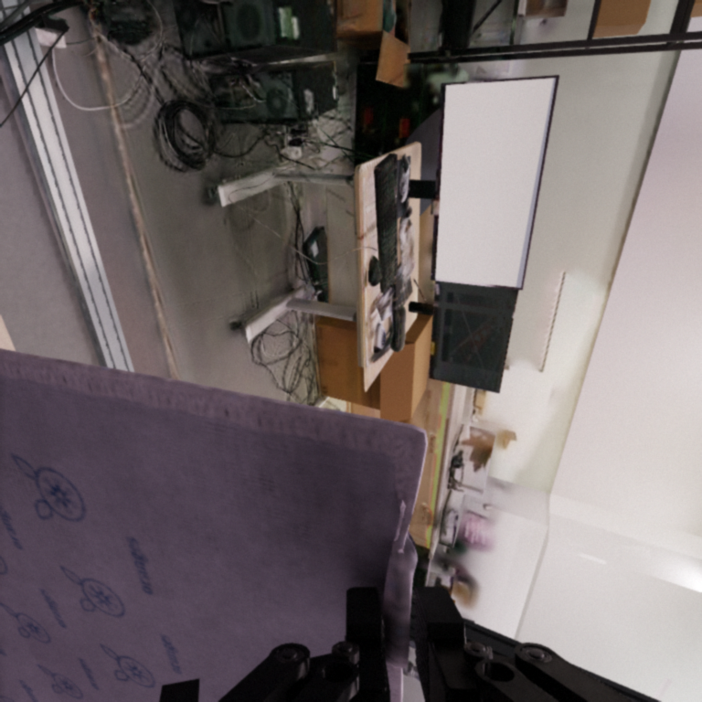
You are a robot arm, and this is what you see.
Would point [373, 587] be more than 6 centimeters from the camera in this shot? (yes/no) yes
How much farther away does point [462, 325] sit than point [181, 493]? 158.8 centimeters
Depth reading at point [46, 611]? 18.2 centimeters
I'd like the distance from the camera to point [385, 247]. 146.7 centimeters
